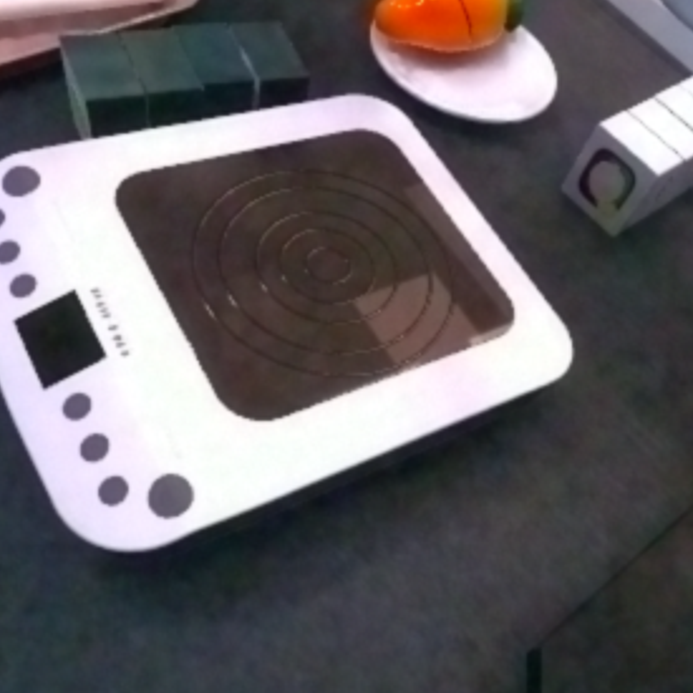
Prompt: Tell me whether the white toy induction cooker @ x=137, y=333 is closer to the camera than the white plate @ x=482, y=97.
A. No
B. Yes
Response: B.

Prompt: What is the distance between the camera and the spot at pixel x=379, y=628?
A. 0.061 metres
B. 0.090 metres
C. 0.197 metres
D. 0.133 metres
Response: C.

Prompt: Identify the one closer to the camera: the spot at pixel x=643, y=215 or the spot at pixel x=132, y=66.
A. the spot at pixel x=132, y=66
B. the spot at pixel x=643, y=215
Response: A.

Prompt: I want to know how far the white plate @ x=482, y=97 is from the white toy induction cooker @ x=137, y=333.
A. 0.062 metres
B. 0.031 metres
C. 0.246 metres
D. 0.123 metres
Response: C.

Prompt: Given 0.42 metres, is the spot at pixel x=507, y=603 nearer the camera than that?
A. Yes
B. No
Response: A.

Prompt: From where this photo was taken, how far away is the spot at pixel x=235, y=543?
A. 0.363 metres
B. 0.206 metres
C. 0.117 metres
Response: B.

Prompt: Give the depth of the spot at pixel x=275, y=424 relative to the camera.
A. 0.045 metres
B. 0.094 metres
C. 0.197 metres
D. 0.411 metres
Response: C.

